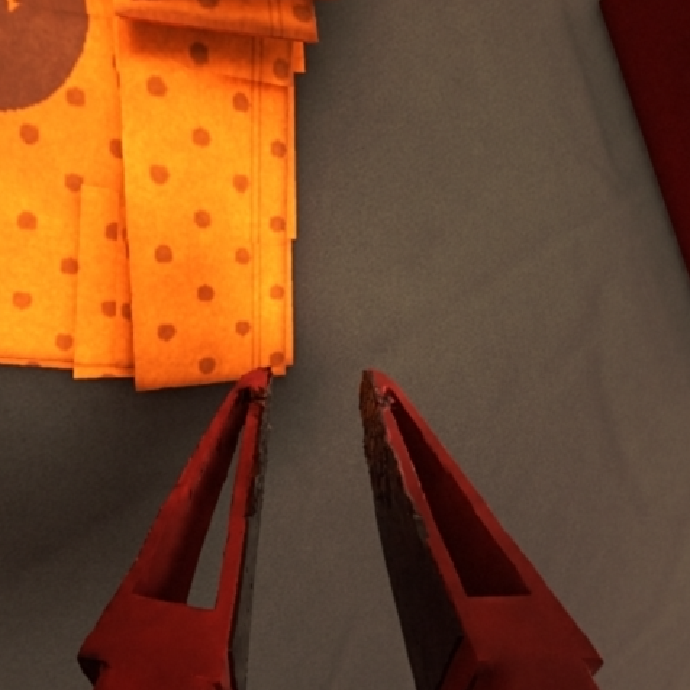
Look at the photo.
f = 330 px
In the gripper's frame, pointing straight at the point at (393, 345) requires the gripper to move down.
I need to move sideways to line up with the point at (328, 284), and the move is 11 millimetres to the right.
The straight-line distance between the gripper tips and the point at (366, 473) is 140 millimetres.
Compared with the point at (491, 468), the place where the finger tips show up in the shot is higher.
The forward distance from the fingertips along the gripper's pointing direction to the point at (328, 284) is 99 millimetres.
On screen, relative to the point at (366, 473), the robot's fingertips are higher.
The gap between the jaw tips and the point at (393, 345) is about 116 millimetres.
